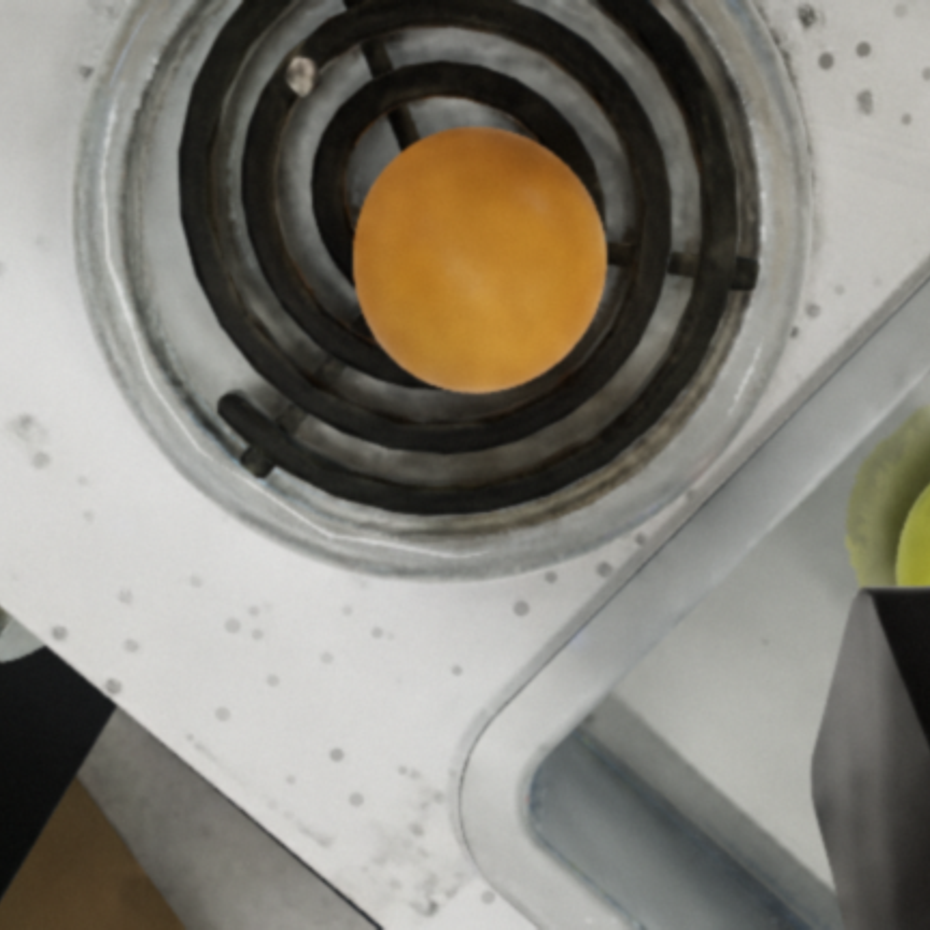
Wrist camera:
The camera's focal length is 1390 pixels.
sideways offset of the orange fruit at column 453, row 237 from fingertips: Right 0.01 m.
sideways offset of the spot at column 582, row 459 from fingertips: Right 0.03 m.
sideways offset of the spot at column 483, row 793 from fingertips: Right 0.02 m.
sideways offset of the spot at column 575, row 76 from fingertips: Right 0.03 m.
